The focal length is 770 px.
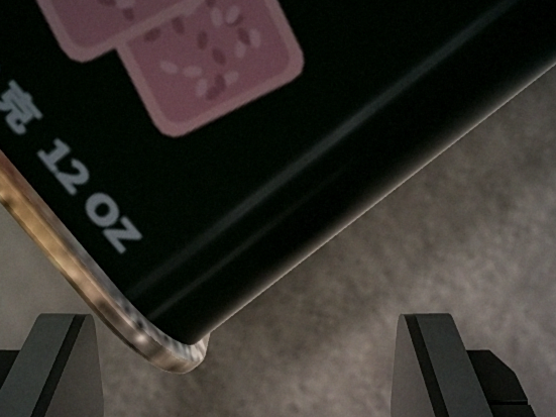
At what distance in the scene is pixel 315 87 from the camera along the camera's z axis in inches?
3.70

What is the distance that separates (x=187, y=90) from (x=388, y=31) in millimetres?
26

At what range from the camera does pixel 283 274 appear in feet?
0.35

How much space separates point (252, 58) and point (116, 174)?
0.02 m

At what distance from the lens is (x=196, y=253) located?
0.318 feet

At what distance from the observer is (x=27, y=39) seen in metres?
0.09

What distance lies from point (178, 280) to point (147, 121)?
0.067 feet

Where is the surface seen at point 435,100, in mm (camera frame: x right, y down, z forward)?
(20, -13, 96)

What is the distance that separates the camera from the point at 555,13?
3.74 inches

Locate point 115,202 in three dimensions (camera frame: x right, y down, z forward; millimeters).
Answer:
(-20, -1, 96)

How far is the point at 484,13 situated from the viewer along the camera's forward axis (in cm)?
9.3

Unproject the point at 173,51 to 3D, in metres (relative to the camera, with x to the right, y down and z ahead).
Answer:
(-0.013, -0.019, 0.093)

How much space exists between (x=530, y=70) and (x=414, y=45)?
1.7 centimetres

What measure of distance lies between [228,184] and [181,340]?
0.078 feet

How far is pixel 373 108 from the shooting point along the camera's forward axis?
0.311 ft

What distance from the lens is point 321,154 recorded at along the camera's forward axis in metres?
0.10

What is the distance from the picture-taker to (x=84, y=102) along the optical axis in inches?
3.69
